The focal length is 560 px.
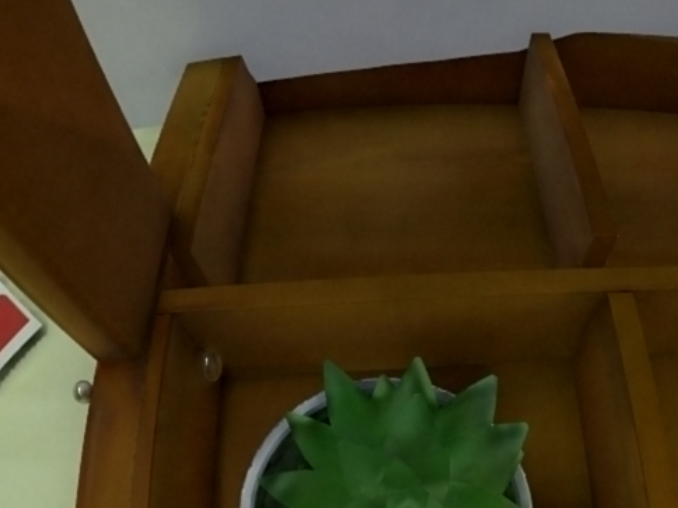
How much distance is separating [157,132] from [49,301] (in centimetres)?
17.6

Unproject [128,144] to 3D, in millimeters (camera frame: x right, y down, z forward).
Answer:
(-57, -30, 142)

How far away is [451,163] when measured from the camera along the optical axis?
230 millimetres

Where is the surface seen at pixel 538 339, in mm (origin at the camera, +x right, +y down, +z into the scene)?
(61, 26, 163)

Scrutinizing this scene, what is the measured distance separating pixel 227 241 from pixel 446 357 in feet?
0.289

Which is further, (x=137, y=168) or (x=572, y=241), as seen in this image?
(x=572, y=241)

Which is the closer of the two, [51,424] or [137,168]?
[137,168]

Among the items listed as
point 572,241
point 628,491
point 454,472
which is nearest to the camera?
point 454,472

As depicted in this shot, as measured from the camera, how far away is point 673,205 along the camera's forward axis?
20.6 centimetres

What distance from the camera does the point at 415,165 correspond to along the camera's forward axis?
231 millimetres

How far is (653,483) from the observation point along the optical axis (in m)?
0.107

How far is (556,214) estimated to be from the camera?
191 millimetres

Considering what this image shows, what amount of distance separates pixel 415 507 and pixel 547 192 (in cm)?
15.4

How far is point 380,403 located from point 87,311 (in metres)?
0.072

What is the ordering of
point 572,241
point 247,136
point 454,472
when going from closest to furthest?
point 454,472, point 572,241, point 247,136

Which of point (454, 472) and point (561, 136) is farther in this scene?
point (561, 136)

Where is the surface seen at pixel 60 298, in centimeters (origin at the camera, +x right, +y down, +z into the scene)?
(-6.3, 0.8, 11.5)

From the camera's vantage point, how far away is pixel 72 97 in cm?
11.4

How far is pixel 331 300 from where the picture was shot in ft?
0.483

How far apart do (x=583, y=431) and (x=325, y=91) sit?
0.180m

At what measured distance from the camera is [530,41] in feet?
0.710

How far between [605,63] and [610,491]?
18.5 cm

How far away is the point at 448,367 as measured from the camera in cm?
17.9
